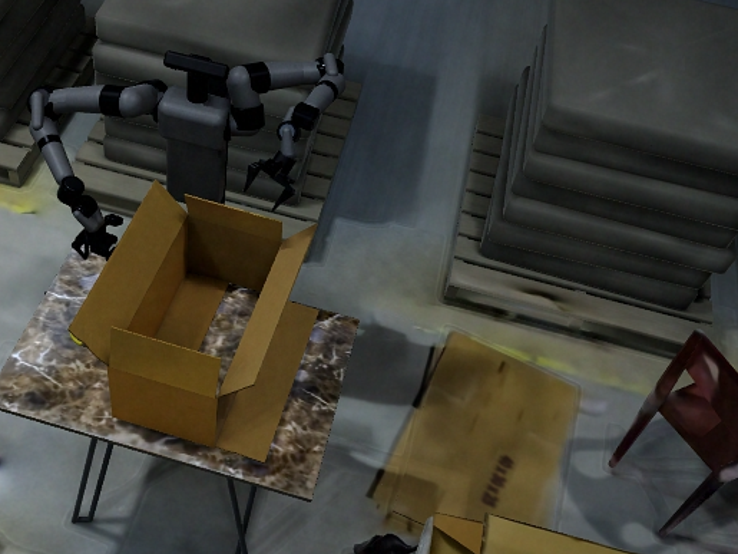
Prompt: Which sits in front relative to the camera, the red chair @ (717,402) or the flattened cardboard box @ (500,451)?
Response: the red chair

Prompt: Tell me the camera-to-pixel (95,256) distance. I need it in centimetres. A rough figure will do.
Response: 271 cm

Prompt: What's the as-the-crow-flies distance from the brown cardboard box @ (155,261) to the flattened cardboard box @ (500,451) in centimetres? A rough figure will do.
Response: 163 cm

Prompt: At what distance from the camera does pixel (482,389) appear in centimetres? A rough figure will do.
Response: 357 cm

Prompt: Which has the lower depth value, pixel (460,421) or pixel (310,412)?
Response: pixel (310,412)

